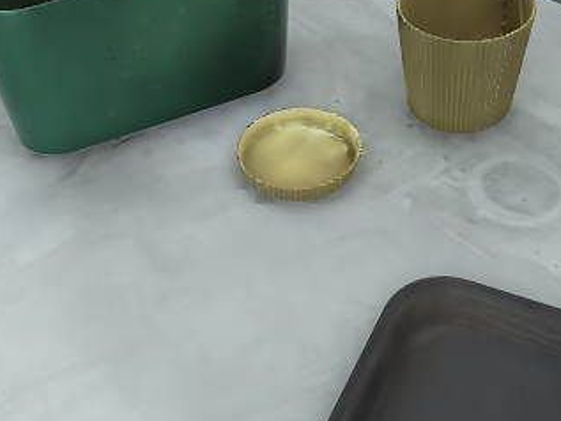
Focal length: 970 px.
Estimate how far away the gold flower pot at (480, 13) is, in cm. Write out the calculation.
Real size: about 8.6 cm
Edges: (401, 50), (525, 50)
Size in pixels = 525 - 401 = 124 px
Depth = focal length * real size / size in pixels = 970 * 8.6 / 124 = 67.3 cm
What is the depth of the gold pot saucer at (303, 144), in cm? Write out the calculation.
Real size: about 9.3 cm
Edges: (235, 153), (361, 153)
Size in pixels = 361 - 235 = 126 px
Depth = focal length * real size / size in pixels = 970 * 9.3 / 126 = 71.6 cm
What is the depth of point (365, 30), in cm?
83.9
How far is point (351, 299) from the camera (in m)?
0.620
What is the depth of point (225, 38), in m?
0.730
